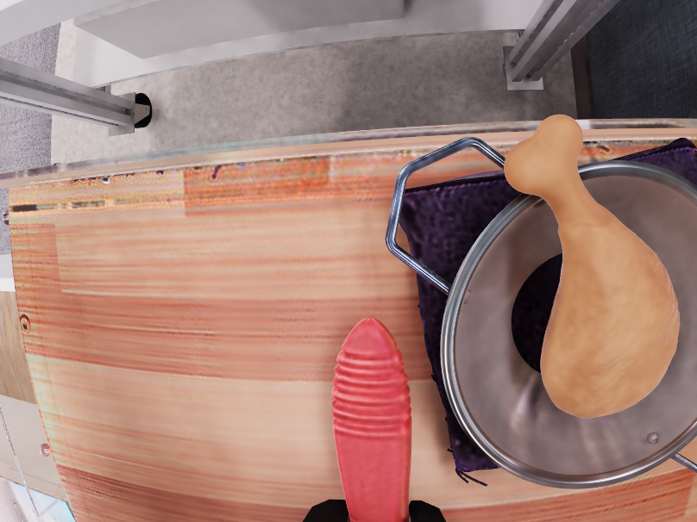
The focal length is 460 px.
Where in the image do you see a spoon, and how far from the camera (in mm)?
(367, 452), 121 mm

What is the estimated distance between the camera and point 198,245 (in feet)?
0.536

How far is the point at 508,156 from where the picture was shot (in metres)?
0.096

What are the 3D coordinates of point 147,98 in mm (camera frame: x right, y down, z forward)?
(-355, -265, 713)

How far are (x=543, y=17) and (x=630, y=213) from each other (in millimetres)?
370

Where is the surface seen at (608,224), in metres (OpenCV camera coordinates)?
(0.060, -0.007, 0.095)

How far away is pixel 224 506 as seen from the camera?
17.9cm

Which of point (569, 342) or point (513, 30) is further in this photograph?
point (513, 30)

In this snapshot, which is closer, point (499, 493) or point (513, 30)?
point (499, 493)

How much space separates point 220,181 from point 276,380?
0.074m

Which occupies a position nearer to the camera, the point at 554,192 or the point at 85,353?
the point at 554,192

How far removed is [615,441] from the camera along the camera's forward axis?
123mm

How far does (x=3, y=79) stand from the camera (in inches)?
15.82

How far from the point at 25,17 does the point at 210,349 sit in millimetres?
219

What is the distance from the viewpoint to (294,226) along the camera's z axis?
15.7cm

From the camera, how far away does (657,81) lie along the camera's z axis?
38.4cm

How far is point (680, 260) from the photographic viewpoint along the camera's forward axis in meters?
0.119

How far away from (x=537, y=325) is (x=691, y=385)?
5.7cm

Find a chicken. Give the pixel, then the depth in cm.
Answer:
(609, 358), 10.0 cm

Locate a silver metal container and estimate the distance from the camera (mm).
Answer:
(478, 313), 132 mm
